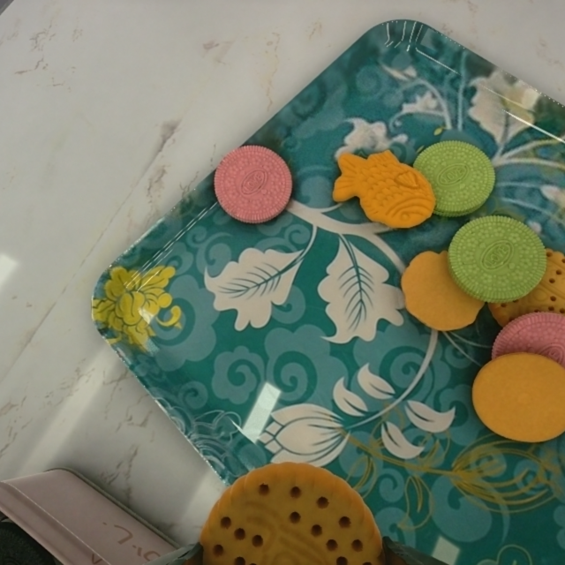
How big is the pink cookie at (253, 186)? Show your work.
True span ≈ 4.5 cm
Edges: (253, 145), (253, 223)
Span in pixels = 223 - 145 = 78 px
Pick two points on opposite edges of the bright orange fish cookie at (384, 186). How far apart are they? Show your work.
True span ≈ 3.5 cm
Edges: (368, 217), (398, 161)
Span in pixels = √((398 - 368)² + (217 - 161)²) = 64 px
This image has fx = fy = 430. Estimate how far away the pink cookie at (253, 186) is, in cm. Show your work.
Depth = focal length × true span / span in pixels = 430 × 4.5 / 78 = 24.8 cm
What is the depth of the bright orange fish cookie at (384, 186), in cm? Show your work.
Depth = focal length × true span / span in pixels = 430 × 3.5 / 64 = 23.5 cm
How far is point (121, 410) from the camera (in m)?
0.234
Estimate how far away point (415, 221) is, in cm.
22.4
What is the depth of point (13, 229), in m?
0.278
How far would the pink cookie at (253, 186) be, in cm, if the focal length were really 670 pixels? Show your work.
Depth = focal length × true span / span in pixels = 670 × 4.5 / 78 = 38.7 cm
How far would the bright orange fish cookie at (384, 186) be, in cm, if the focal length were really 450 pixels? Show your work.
Depth = focal length × true span / span in pixels = 450 × 3.5 / 64 = 24.6 cm
